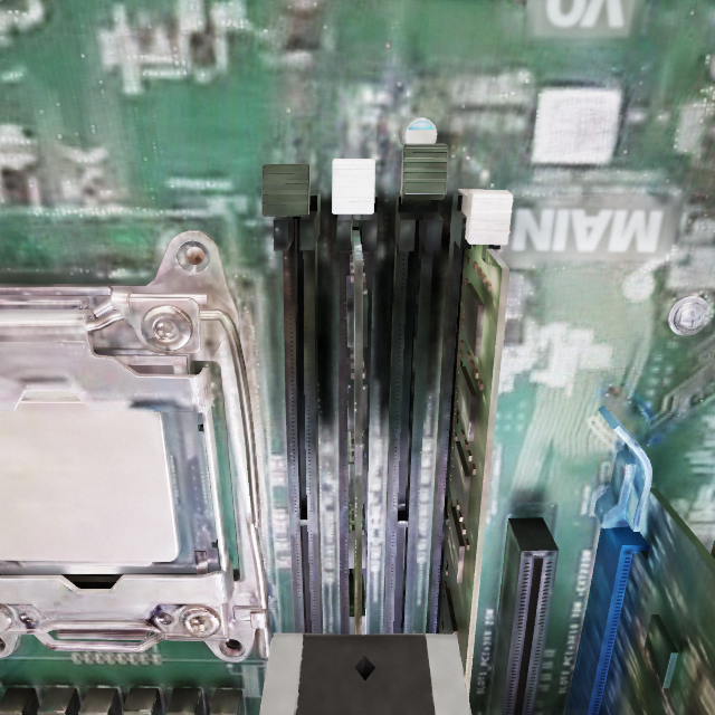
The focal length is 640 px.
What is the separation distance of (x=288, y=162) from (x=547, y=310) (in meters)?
0.055

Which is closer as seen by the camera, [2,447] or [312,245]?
[312,245]

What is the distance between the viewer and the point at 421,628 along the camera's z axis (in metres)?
0.152

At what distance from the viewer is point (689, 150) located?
0.362ft

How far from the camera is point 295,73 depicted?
0.105 metres

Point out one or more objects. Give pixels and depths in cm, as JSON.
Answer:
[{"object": "green ram module", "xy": [475, 333], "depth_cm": 9.7}]

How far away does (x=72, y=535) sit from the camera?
0.437 ft

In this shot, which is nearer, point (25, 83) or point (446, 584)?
point (25, 83)

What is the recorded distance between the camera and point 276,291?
0.391 ft

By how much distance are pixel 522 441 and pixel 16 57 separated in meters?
0.115

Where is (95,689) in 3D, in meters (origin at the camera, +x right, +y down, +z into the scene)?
(-0.066, 0.083, 0.160)

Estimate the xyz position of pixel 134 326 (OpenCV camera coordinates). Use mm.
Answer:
(-40, -6, 116)

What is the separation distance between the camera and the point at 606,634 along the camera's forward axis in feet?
0.456

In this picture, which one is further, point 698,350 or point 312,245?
point 698,350

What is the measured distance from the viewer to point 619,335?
0.405 feet

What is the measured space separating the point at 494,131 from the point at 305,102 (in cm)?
3.2

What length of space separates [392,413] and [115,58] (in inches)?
3.05

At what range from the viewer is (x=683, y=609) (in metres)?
0.114
